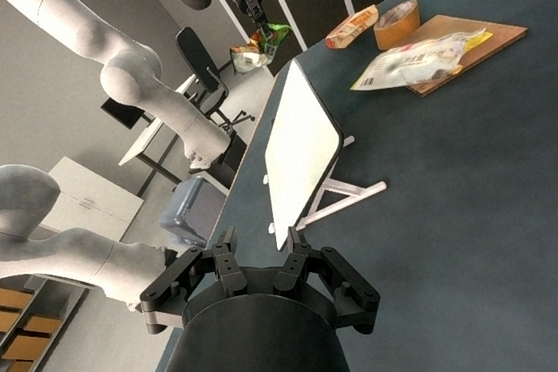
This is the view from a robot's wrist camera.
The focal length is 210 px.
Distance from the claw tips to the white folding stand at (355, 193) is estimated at 205 millimetres.
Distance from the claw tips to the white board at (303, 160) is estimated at 138 millimetres.
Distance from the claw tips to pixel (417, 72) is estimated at 424 millimetres.
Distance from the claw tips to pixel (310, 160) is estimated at 124 millimetres.
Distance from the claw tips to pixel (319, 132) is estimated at 145 millimetres.
